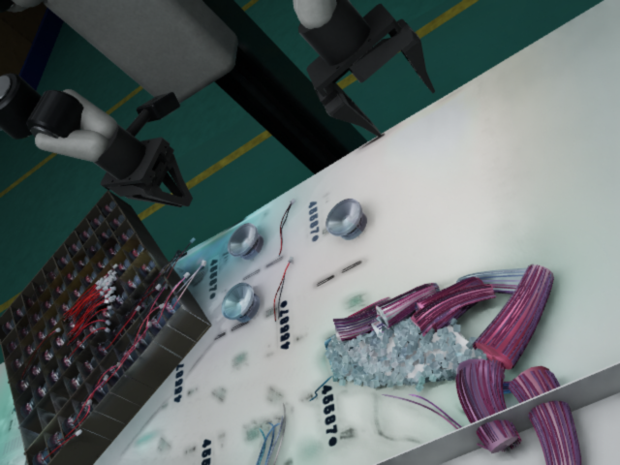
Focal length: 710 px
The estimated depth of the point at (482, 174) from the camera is 835 mm.
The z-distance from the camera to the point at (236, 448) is 854 mm.
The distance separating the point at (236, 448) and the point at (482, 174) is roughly 439 mm.
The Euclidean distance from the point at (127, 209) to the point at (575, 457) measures 930 mm.
